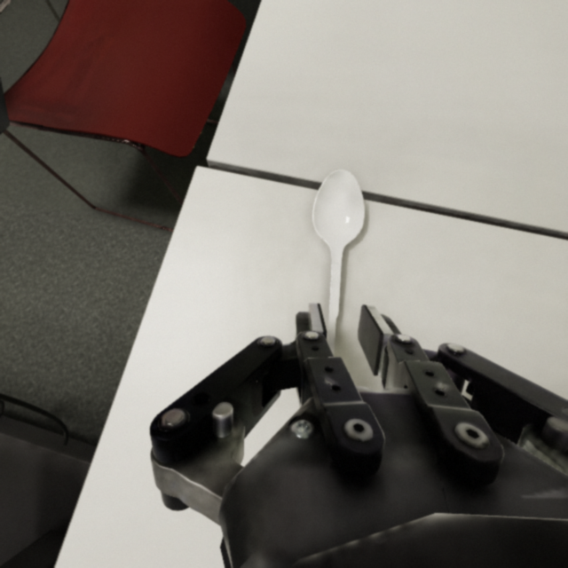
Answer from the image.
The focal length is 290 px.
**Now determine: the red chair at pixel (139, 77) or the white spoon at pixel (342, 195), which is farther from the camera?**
the red chair

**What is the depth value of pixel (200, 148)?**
110.4 cm

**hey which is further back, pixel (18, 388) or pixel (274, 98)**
pixel (18, 388)

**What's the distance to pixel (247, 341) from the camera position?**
19.6 cm

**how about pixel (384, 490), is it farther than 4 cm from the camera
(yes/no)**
yes

